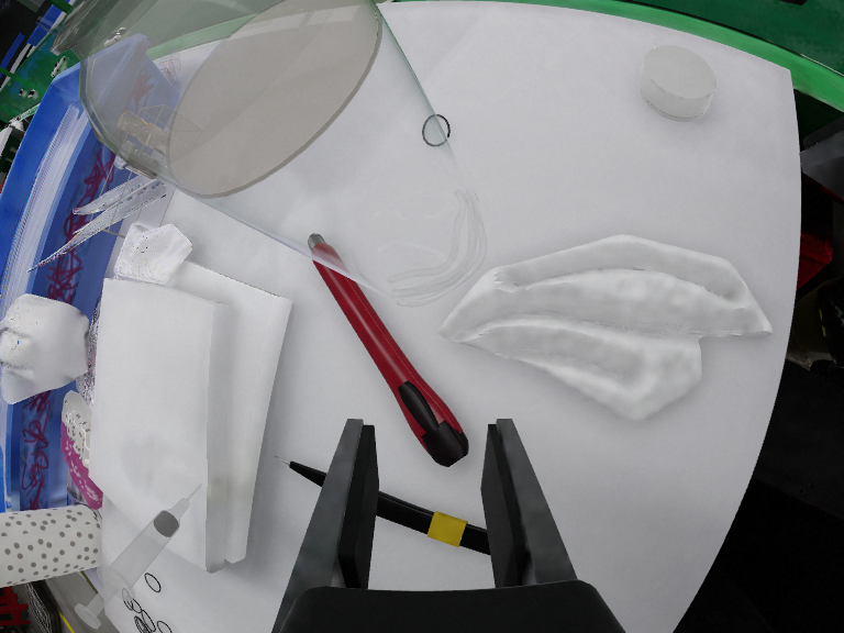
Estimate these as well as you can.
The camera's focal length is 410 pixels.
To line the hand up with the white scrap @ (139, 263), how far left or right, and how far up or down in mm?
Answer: 185 mm to the left and 25 mm up to line up with the white scrap @ (139, 263).
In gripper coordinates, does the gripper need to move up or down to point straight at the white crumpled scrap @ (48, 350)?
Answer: To aim directly at the white crumpled scrap @ (48, 350), the end effector must shift, in its own frame, down.
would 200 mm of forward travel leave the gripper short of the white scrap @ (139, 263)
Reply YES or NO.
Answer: NO
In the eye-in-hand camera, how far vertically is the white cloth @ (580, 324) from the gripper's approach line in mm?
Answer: Approximately 17 mm up.
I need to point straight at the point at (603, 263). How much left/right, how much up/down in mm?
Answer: Correction is 72 mm to the right and 37 mm up.
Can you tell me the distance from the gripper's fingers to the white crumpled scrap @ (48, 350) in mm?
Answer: The fingertips are 334 mm from the white crumpled scrap @ (48, 350).
